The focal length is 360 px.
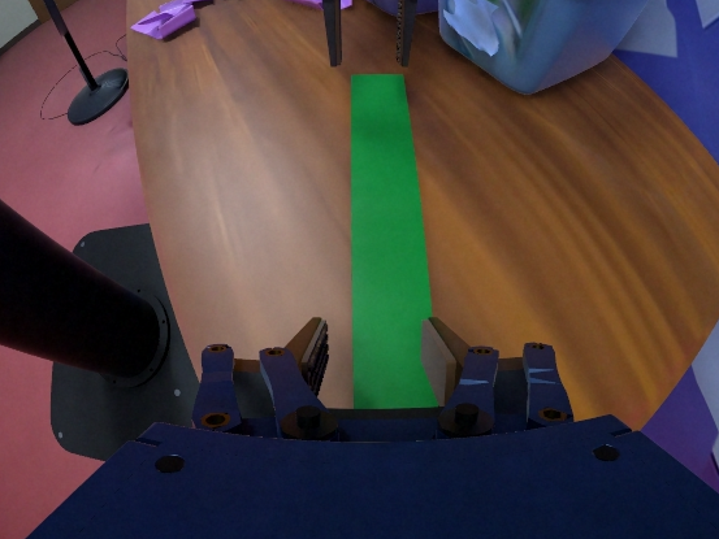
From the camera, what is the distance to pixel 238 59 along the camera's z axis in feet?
1.078

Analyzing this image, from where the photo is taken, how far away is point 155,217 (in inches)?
9.97

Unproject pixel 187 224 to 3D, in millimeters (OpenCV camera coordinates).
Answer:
(-131, -34, 250)

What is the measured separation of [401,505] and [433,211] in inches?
9.11

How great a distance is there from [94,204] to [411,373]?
1466mm

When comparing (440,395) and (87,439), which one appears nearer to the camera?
(440,395)

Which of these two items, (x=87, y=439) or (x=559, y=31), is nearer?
(x=559, y=31)

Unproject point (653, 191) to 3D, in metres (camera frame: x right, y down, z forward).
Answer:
(0.286, -0.074, 0.259)

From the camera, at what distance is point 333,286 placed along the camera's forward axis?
23.0 centimetres

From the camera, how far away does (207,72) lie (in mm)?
323

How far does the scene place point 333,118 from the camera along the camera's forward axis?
286mm

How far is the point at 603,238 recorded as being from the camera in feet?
0.788

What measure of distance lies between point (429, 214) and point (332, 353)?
0.118 meters

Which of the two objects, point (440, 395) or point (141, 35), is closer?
point (440, 395)

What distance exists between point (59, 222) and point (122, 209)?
0.372 m

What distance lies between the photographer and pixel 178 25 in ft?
1.157

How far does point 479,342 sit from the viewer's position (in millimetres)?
214

